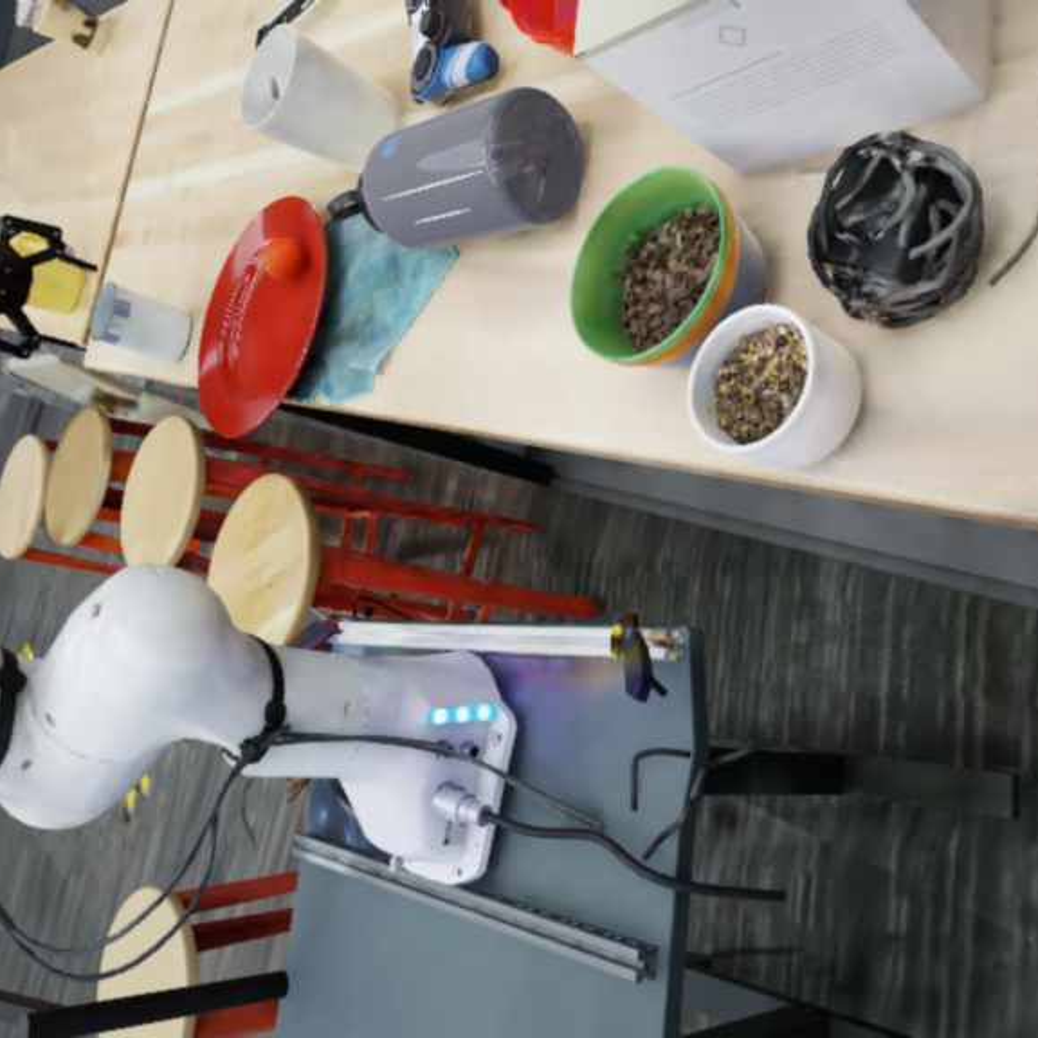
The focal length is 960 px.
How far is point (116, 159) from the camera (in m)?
1.512
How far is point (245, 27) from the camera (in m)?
1.233
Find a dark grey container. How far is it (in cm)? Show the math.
Pixel: (460, 195)
Endpoints: (453, 110), (495, 235)
Apparent span = √((495 − 453)² + (235 − 110)²) = 132 px
True span ≈ 9.2 cm
Distance = focal length × true span ÷ apparent span = 960 × 9.2 ÷ 132 = 66.9 cm
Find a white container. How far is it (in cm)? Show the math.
Pixel: (792, 444)
Endpoints: (697, 351), (850, 427)
Apparent span = √((850 − 697)² + (427 − 351)²) = 171 px
True span ≈ 9.3 cm
Distance = focal length × true span ÷ apparent span = 960 × 9.3 ÷ 171 = 52.2 cm
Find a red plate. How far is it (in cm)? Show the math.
Pixel: (236, 377)
Endpoints: (222, 435), (301, 198)
Apparent span = √((301 − 222)² + (435 − 198)²) = 250 px
True span ≈ 25.6 cm
Distance = focal length × true span ÷ apparent span = 960 × 25.6 ÷ 250 = 98.3 cm
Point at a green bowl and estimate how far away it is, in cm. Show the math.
Pixel: (590, 274)
Endpoints: (603, 358), (697, 171)
Apparent span = √((697 − 603)² + (358 − 171)²) = 209 px
True span ≈ 12.0 cm
Distance = focal length × true span ÷ apparent span = 960 × 12.0 ÷ 209 = 55.1 cm
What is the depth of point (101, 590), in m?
0.668
